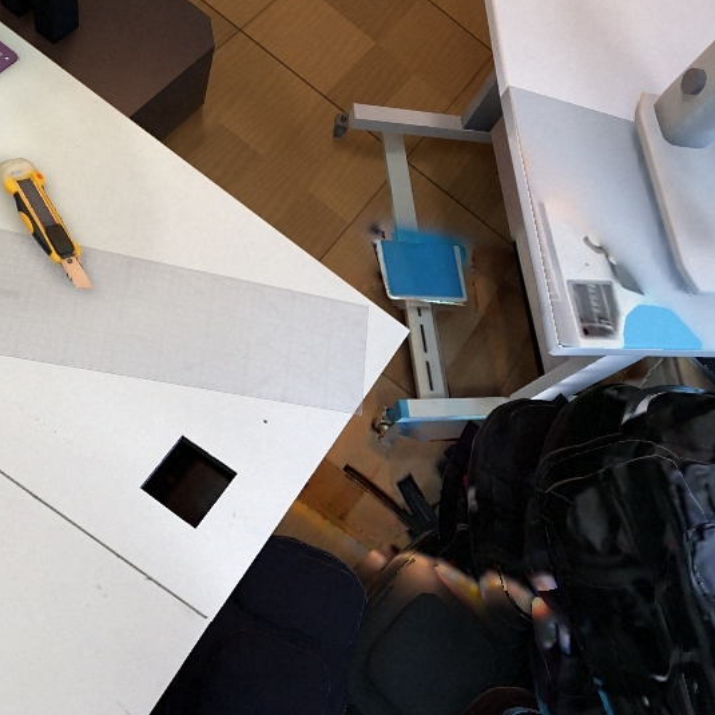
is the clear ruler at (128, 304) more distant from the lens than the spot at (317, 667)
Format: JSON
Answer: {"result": false}
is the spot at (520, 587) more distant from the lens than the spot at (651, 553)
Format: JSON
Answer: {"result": true}
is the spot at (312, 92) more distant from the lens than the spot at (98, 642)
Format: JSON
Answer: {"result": true}
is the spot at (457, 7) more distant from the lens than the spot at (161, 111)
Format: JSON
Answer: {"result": true}
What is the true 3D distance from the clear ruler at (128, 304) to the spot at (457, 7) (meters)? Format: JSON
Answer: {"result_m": 2.04}
